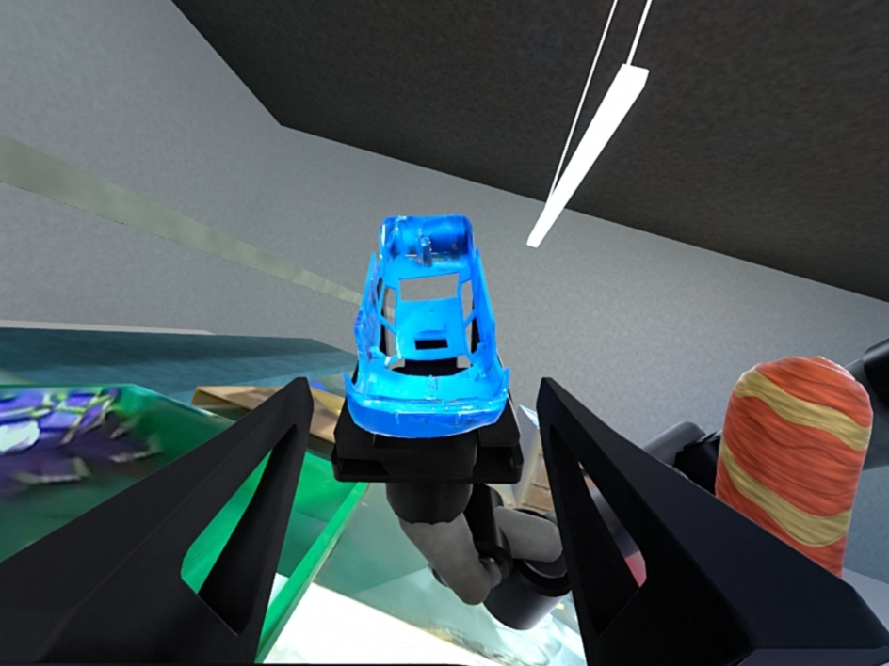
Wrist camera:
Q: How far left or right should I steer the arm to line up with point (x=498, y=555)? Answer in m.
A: right 0.044
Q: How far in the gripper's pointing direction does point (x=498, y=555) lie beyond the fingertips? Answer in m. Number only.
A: 0.020
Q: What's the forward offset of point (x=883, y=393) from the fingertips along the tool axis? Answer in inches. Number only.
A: 4.0
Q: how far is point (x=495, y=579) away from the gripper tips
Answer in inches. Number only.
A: 7.8
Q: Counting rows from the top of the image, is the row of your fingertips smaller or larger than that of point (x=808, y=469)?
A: smaller
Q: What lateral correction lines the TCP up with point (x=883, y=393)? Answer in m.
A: right 0.332
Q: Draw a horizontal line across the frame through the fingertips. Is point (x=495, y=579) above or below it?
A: below
